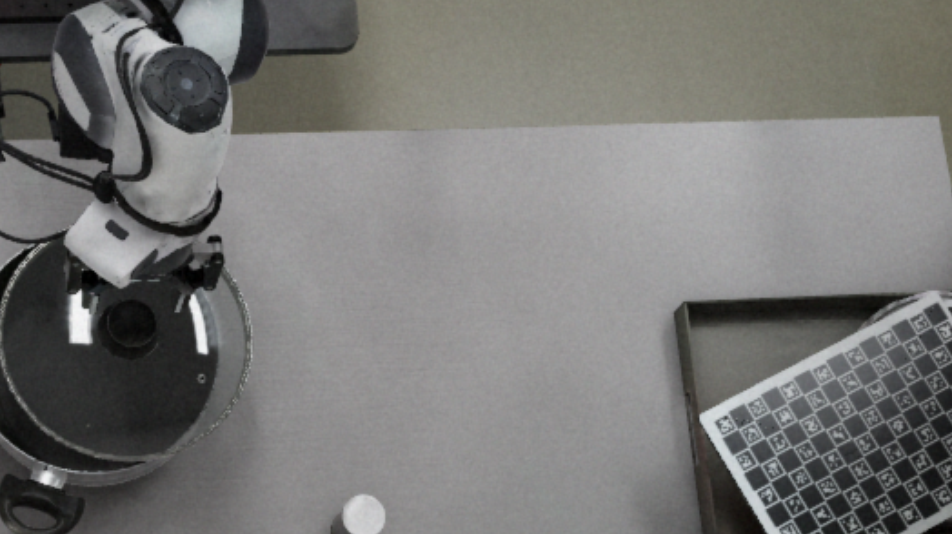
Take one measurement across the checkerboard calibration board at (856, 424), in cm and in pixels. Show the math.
True size ≈ 19.7 cm
Endpoints: (817, 354), (917, 533)
Size in pixels = sqrt((917 - 817)^2 + (533 - 354)^2) = 205 px
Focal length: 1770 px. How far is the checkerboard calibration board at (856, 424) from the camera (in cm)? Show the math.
Depth = focal length * true size / size in pixels = 1770 * 19.7 / 205 = 170.1 cm
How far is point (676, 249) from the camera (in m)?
1.880
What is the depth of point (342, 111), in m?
2.878
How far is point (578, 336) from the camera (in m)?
1.843
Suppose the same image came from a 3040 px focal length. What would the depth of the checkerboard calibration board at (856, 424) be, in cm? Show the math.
Depth = focal length * true size / size in pixels = 3040 * 19.7 / 205 = 292.1 cm
